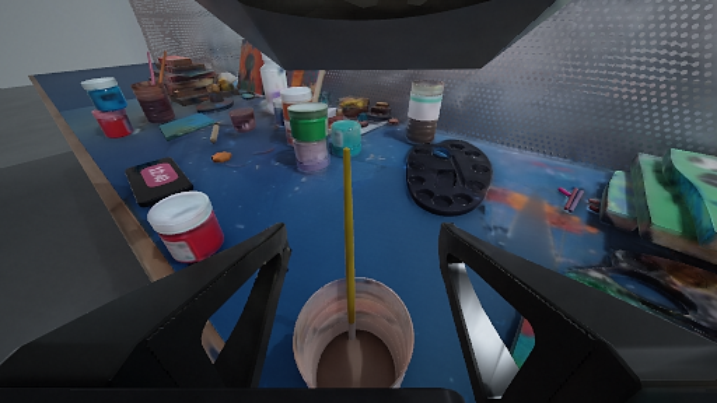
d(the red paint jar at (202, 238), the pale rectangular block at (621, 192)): 54.2 cm
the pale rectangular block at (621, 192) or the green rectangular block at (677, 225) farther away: the pale rectangular block
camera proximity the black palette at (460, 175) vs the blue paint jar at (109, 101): the black palette
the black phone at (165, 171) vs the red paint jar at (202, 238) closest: the red paint jar
